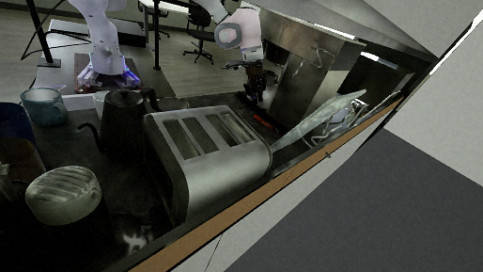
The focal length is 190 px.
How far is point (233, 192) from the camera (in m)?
0.468
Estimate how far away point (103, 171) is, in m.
0.502
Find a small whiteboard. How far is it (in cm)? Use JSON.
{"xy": [281, 139], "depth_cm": 57.4}
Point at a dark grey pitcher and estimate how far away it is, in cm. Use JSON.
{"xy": [119, 137], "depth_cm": 51.9}
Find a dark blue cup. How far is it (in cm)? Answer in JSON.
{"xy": [3, 123], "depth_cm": 39.7}
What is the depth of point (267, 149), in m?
0.482
